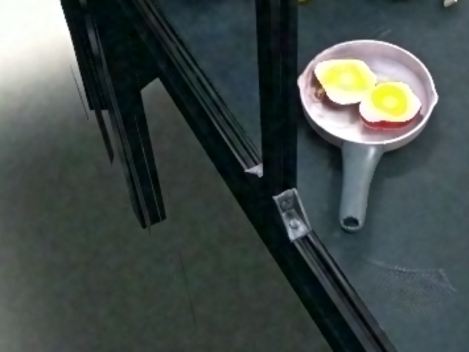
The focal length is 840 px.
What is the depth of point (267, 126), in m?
0.61
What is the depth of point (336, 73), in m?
0.76
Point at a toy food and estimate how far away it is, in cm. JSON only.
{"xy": [400, 114], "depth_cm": 72.1}
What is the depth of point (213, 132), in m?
0.75
